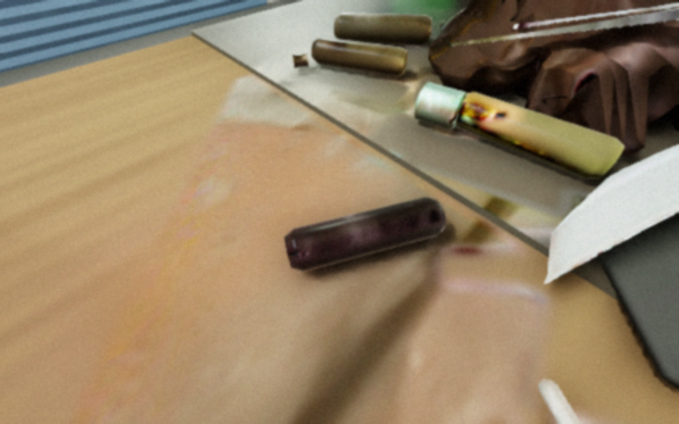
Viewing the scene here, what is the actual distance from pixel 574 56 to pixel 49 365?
0.184 meters

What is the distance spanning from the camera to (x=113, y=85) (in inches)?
6.06

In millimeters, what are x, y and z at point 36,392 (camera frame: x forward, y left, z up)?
(63, 67, -40)

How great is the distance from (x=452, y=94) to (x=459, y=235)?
0.056 m

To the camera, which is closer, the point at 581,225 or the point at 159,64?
the point at 581,225

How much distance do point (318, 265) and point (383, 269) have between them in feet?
0.063

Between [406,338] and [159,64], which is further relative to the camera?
[159,64]

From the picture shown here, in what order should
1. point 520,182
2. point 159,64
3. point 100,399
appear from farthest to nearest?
1. point 159,64
2. point 520,182
3. point 100,399

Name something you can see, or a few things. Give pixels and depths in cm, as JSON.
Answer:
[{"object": "olive brown cylinder", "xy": [368, 53], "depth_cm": 14.1}, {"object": "thin white strip", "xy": [557, 408], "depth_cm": 5.7}, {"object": "dark purple bar", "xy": [368, 232], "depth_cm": 7.5}]

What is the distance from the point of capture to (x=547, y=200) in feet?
0.306

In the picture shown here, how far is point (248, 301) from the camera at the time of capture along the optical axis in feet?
0.249

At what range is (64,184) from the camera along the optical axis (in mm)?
105

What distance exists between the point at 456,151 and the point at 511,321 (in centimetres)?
6.3

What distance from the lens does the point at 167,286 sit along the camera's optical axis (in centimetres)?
7.9

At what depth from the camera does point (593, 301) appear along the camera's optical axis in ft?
0.245

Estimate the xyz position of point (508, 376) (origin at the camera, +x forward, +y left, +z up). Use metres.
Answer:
(0.064, -0.038, -0.037)

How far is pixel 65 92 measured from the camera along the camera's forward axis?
5.90 inches

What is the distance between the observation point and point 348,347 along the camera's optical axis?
0.224 ft
